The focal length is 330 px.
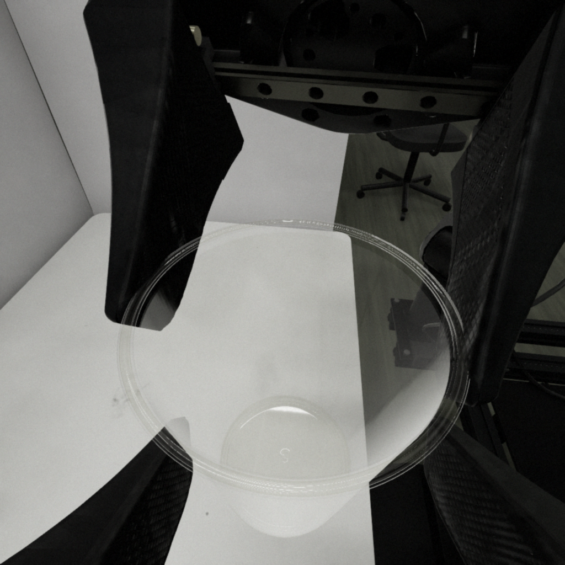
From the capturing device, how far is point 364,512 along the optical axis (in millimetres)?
355

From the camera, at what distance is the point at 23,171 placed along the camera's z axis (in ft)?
1.902

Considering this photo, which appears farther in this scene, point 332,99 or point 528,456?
point 528,456

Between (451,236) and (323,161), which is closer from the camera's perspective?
(451,236)

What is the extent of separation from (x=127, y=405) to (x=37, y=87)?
23.35 inches

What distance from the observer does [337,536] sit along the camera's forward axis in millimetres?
340

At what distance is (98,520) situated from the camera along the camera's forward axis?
0.064m

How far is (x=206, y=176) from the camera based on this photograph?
0.325ft

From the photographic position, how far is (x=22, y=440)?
0.401 meters

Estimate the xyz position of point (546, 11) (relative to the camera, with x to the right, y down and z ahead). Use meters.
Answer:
(0.050, -0.051, 0.062)

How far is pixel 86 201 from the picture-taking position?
0.754 m

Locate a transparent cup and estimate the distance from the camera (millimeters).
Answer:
(239, 394), 138 millimeters

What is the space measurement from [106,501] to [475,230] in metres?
0.101

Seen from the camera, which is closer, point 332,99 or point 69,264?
point 332,99

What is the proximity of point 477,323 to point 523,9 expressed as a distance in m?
0.069

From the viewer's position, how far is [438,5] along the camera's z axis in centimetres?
7.3

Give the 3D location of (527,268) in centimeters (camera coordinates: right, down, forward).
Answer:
(4.4, -0.2, 5.9)

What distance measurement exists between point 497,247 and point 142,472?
3.62 inches
